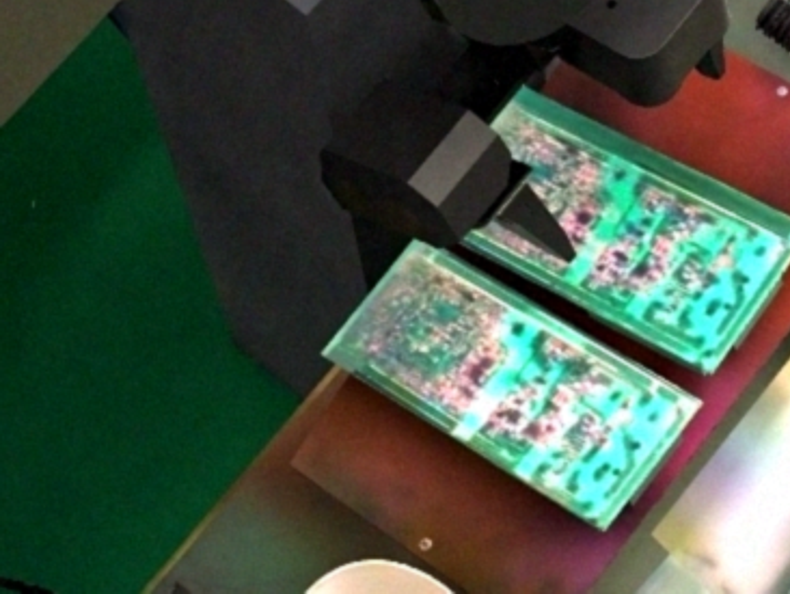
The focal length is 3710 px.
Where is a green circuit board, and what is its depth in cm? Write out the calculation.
Pixel: (426, 348)
Edges: (470, 447), (554, 313)
Apparent size = √((554 − 470)² + (447 − 313)²) = 158 px
Actual size ≈ 6.2 cm
Distance = focal length × actual size ÷ apparent size = 3710 × 6.2 ÷ 158 = 145.6 cm
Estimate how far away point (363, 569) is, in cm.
137.3
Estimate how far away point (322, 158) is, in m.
1.251
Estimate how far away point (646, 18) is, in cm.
120.0
